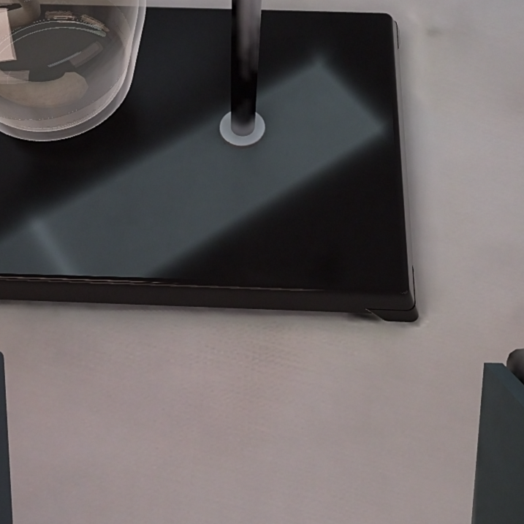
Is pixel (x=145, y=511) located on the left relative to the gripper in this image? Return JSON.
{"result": true}
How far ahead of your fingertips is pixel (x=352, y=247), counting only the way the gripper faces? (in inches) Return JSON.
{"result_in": 6.3}
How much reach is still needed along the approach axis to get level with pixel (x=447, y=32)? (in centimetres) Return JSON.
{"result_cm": 23.5}
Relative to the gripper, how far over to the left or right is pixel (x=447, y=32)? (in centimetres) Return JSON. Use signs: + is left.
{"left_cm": -8.3}
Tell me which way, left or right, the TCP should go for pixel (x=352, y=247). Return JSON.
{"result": "right"}
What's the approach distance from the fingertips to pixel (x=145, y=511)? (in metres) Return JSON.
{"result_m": 0.119}
